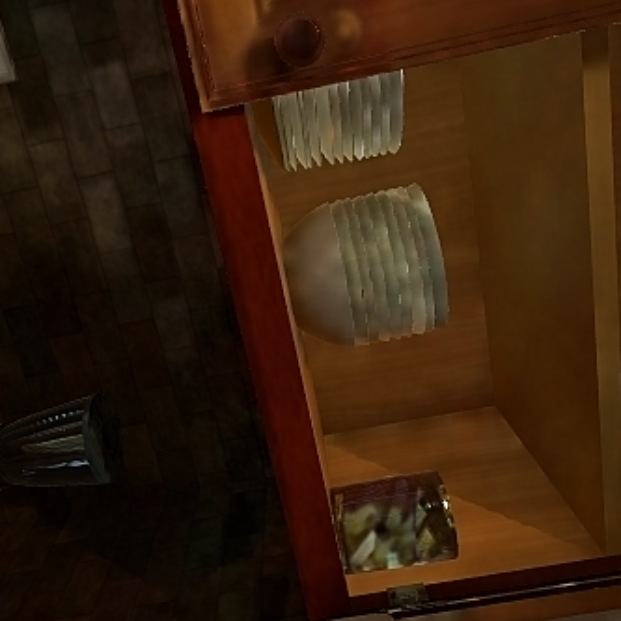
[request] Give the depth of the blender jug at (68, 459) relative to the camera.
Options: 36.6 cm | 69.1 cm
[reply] 69.1 cm
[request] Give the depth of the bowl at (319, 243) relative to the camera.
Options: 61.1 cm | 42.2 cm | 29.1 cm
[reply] 61.1 cm
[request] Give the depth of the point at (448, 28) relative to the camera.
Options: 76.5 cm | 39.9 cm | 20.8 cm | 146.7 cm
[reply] 39.9 cm
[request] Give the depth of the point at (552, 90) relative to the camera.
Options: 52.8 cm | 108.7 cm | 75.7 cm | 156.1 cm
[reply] 52.8 cm
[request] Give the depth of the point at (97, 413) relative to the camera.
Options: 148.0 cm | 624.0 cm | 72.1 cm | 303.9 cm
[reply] 72.1 cm
